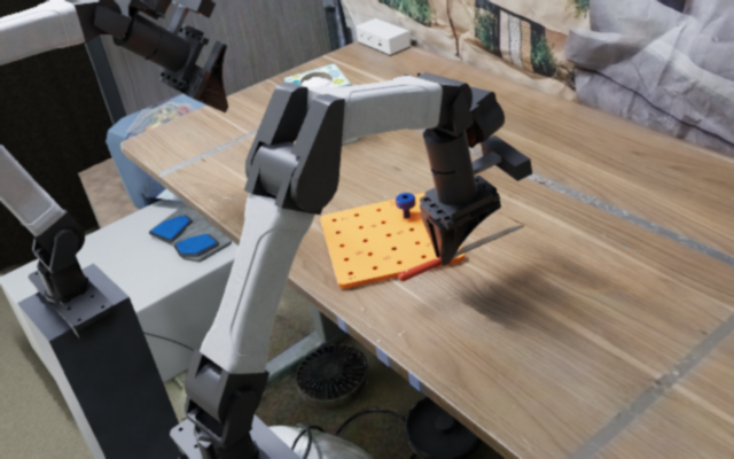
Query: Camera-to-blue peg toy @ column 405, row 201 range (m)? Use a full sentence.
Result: The camera is 1.35 m from the blue peg toy @ column 405, row 201.
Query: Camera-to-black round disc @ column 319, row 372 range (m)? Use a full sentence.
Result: The camera is 2.25 m from the black round disc @ column 319, row 372.
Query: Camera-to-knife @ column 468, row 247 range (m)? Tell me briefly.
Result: The camera is 1.21 m from the knife @ column 468, row 247.
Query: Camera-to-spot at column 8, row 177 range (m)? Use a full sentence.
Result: The camera is 1.18 m from the spot at column 8, row 177.
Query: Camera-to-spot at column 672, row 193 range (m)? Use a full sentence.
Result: The camera is 1.35 m from the spot at column 672, row 193.
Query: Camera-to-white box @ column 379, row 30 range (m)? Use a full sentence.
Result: The camera is 2.00 m from the white box @ column 379, row 30.
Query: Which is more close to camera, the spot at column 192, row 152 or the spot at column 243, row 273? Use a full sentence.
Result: It looks like the spot at column 243, row 273 is nearer.
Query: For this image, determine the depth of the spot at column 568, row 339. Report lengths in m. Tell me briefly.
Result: Estimated at 1.11 m.
